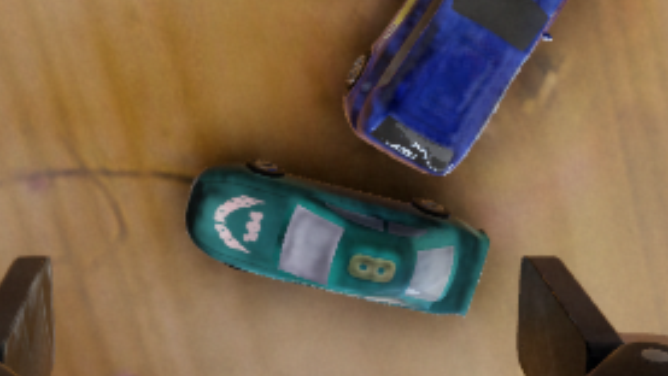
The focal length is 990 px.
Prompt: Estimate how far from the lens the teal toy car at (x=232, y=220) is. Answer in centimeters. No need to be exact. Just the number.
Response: 23

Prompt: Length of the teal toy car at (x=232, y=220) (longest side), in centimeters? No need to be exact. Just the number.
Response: 7

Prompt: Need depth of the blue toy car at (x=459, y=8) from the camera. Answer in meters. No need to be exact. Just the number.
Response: 0.21

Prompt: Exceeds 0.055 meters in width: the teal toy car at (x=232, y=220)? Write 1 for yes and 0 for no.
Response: 0

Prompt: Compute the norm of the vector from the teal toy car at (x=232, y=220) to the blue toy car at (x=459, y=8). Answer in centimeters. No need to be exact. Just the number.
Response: 7

